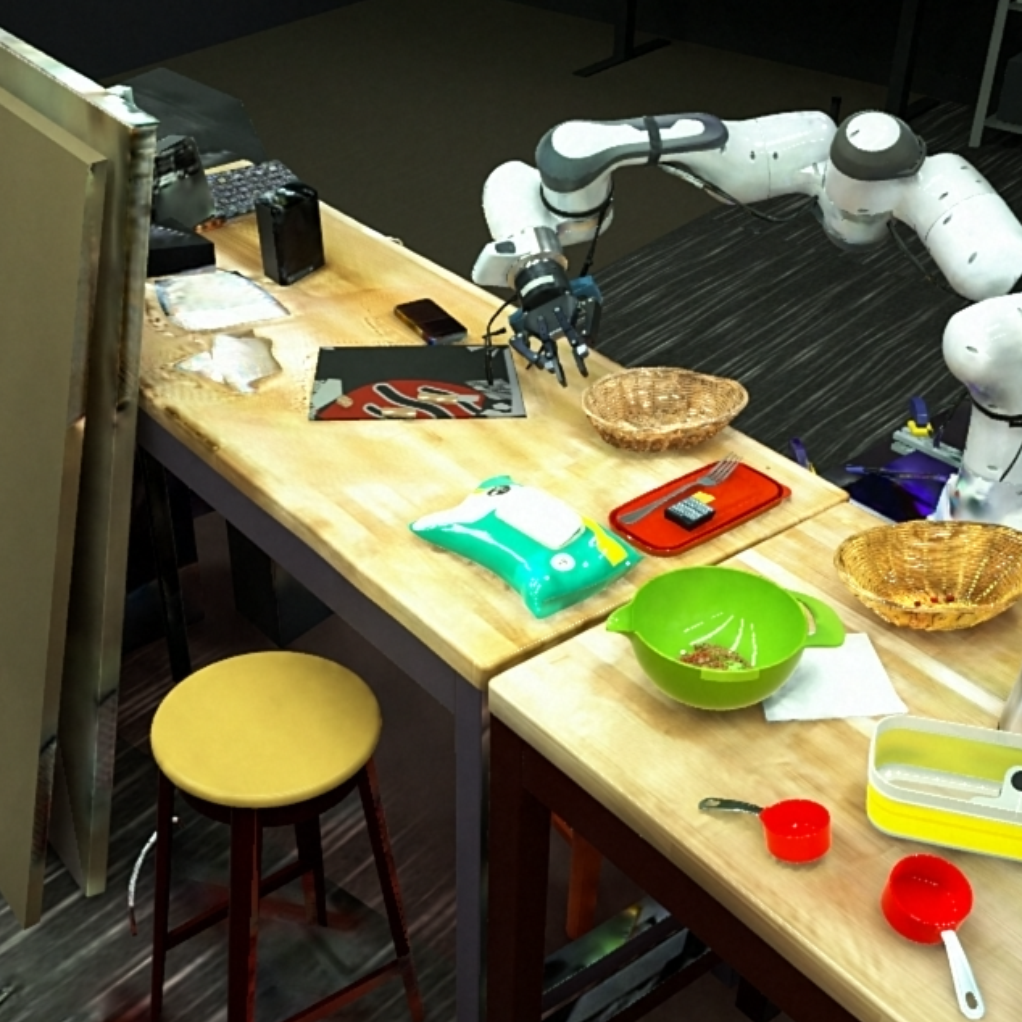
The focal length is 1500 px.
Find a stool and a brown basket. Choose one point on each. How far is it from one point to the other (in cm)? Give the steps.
Stool: at (221, 753), depth ≈ 200.4 cm
Brown basket: at (658, 397), depth ≈ 209.3 cm
Gap in the image plane ≈ 77.4 cm
Depth gap = 209.3 − 200.4 = 8.9 cm
Straight-line distance = √(gap in the image plane² + depth gap²) = √(77.4² + 8.9²) = 77.9 cm
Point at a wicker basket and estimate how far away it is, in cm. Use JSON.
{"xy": [974, 537], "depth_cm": 174.8}
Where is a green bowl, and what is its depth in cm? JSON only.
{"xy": [684, 594], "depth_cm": 166.0}
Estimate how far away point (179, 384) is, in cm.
218.8
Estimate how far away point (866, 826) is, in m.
1.449
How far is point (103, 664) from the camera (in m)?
2.394
